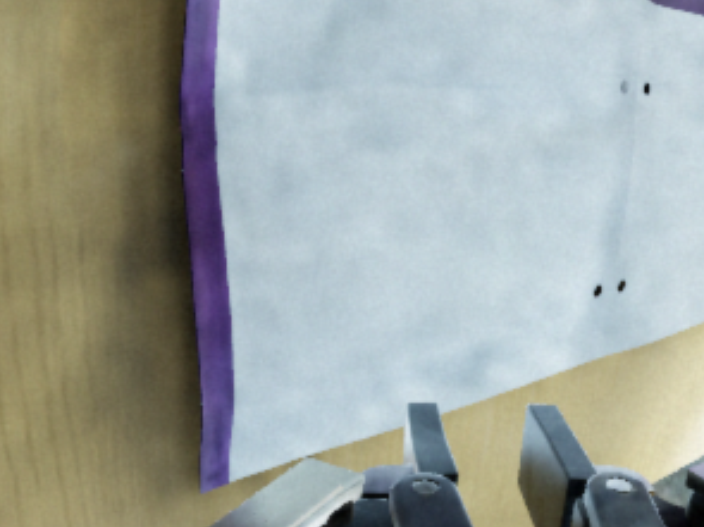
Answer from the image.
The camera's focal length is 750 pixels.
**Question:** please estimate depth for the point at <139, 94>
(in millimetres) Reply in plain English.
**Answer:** I'd estimate 223 mm.

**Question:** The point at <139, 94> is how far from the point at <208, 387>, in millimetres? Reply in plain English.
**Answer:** 100 mm

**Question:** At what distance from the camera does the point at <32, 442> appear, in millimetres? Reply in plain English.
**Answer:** It's about 230 mm away.

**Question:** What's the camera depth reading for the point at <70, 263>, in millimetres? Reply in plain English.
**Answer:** It's roughly 224 mm from the lens.

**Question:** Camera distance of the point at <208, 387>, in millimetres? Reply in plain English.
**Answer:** I'd say 246 mm.

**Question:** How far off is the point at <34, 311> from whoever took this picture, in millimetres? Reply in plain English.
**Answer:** Close to 221 mm.

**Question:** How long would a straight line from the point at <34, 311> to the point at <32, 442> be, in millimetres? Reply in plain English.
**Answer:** My estimate is 47 mm.

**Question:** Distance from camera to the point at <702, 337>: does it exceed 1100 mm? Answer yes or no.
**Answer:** No

